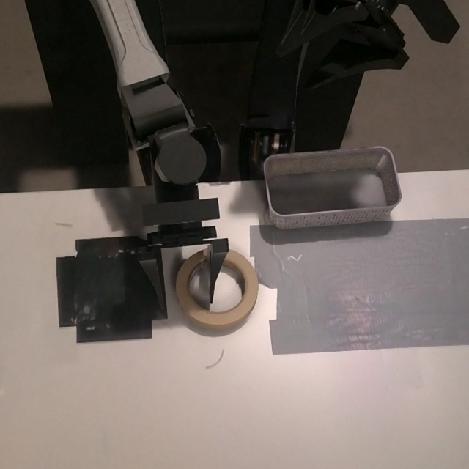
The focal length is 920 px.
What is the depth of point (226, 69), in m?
2.267
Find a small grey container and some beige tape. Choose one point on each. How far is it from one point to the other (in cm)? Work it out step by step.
Small grey container: at (311, 179), depth ≈ 131.4 cm
Beige tape: at (223, 324), depth ≈ 120.4 cm
Offset in the image plane ≈ 23.2 cm
Depth offset = 131.4 - 120.4 = 11.0 cm
Straight-line distance = √(offset in the image plane² + depth offset²) = √(23.2² + 11.0²) = 25.7 cm
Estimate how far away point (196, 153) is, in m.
1.083
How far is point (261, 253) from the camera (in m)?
1.271
